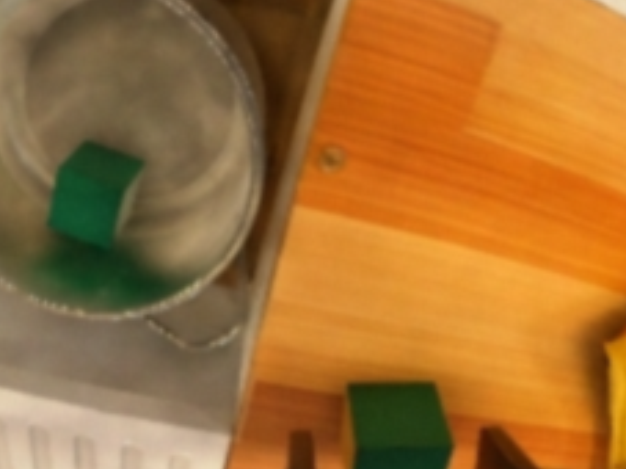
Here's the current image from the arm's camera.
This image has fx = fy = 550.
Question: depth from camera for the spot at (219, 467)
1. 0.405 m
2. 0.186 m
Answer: 2. 0.186 m

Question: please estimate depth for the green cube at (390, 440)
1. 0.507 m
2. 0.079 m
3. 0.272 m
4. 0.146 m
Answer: 4. 0.146 m

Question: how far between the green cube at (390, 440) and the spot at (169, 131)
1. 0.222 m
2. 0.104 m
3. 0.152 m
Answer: 3. 0.152 m

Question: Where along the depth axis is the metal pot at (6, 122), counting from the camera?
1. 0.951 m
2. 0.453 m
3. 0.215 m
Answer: 3. 0.215 m

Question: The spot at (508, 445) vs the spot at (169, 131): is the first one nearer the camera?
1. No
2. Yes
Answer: 2. Yes

